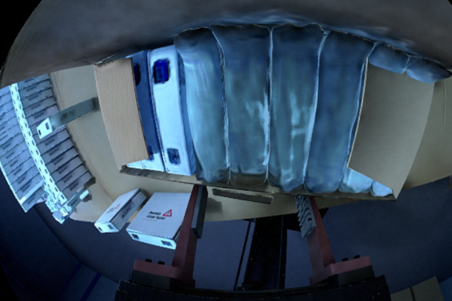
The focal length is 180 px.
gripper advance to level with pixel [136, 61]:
1.5 centimeters
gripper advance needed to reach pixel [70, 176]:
7.2 centimeters
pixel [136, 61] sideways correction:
left: 7.1 centimeters
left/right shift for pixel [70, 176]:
left: 35.6 centimeters
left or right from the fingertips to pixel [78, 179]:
left
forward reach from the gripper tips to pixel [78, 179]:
8.0 centimeters
